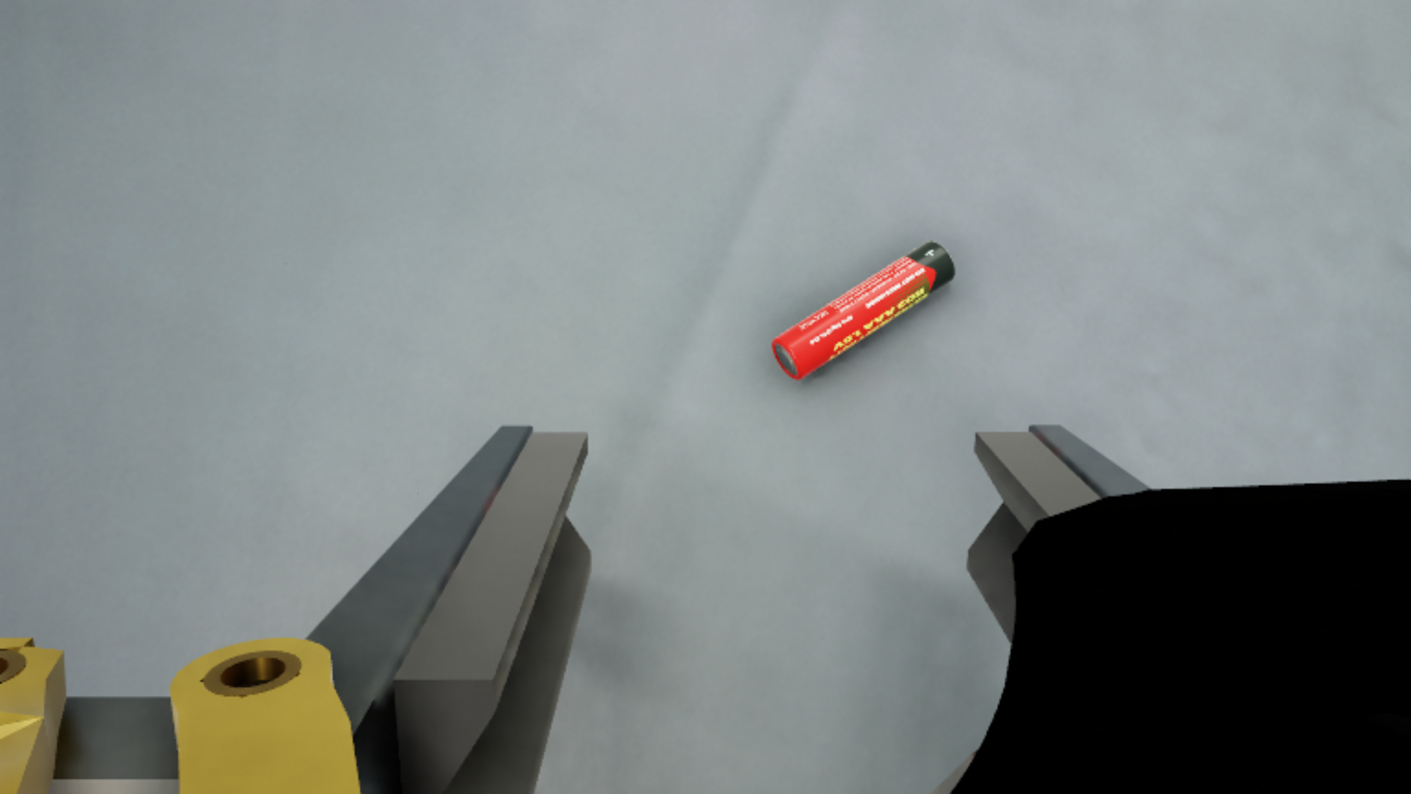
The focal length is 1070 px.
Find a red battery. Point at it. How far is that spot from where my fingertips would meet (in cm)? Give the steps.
Where the fingertips would meet: at (778, 493), depth ≈ 15.2 cm
Red battery: at (884, 296), depth ≈ 22.9 cm
Ahead = object depth − fingertip depth = 22.9 − 15.2 = 7.7 cm
Right of the fingertips ≈ 2.8 cm
Down from the fingertips ≈ -3.5 cm
Total distance = √(ahead² + right² + down²) = √(7.7² + 2.8² + (-3.5)²) = 8.9 cm
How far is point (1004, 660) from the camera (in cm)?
21.1
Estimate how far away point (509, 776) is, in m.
0.095
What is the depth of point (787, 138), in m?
0.256
